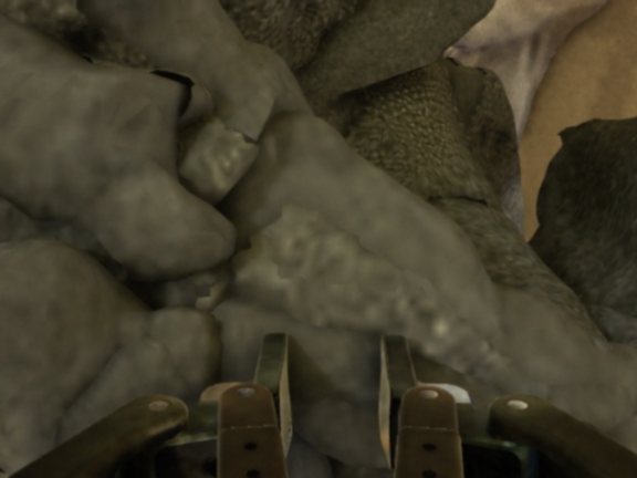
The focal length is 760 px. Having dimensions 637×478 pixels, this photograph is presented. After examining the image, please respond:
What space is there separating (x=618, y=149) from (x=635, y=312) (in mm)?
93

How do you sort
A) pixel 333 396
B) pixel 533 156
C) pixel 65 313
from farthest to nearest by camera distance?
pixel 533 156 → pixel 333 396 → pixel 65 313

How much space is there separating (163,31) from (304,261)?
0.266ft

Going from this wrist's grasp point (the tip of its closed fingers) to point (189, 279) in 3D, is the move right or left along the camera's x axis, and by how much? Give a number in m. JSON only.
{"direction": "left", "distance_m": 0.041}

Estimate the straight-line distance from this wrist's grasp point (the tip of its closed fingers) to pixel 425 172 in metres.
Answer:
0.16

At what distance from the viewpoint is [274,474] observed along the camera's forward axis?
129 millimetres

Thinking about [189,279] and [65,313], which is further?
[189,279]

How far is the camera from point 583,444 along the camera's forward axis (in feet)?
0.48

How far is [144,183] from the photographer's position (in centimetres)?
19.4

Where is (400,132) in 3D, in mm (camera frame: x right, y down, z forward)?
(39, -51, 361)

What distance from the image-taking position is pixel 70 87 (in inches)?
7.34

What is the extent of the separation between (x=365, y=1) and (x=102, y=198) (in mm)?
208

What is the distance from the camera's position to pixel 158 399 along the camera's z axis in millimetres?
164

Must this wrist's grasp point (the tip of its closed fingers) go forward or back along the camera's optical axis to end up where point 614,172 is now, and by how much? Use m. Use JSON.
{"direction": "forward", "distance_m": 0.150}

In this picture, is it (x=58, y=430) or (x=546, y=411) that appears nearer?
(x=546, y=411)

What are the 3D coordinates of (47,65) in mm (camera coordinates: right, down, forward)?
(-68, -43, 190)

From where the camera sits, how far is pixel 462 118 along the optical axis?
421 mm

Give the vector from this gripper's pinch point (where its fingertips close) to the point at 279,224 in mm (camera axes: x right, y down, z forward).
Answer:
(-16, -40, 7)

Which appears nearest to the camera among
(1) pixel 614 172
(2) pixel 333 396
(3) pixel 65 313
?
(3) pixel 65 313

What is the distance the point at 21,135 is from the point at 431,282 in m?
0.12

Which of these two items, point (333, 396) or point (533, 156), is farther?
point (533, 156)

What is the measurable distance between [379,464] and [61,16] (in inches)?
5.97

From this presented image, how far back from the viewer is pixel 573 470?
14.3 centimetres

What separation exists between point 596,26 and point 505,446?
1.731ft

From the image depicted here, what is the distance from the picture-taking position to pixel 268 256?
0.22 meters

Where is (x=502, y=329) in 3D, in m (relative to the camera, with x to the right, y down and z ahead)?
(0.056, 0.027, 0.230)

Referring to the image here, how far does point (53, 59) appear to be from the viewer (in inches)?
7.64
